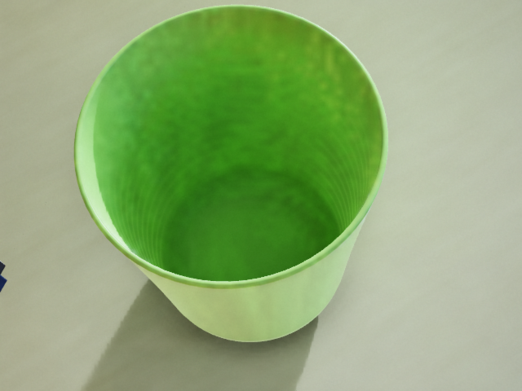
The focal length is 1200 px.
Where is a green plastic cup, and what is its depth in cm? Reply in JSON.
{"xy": [267, 149], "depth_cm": 36.3}
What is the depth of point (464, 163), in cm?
38.2
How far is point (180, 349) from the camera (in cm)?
36.3
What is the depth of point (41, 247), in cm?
37.9
